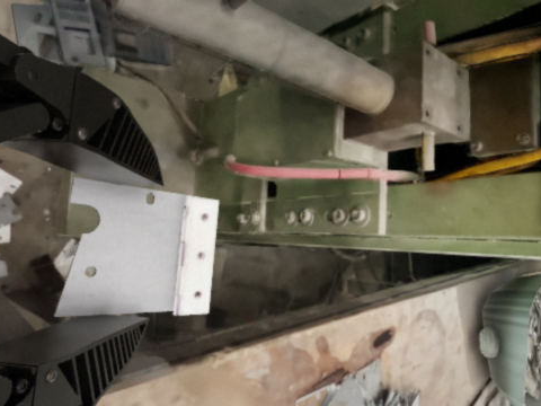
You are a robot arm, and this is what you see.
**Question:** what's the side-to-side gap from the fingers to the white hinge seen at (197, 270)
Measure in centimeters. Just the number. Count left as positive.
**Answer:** -2.2

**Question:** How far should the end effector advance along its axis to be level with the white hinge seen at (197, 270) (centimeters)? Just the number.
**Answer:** 2.2

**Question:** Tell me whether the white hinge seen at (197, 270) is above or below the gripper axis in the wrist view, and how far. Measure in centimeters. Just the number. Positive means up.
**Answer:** -1.0

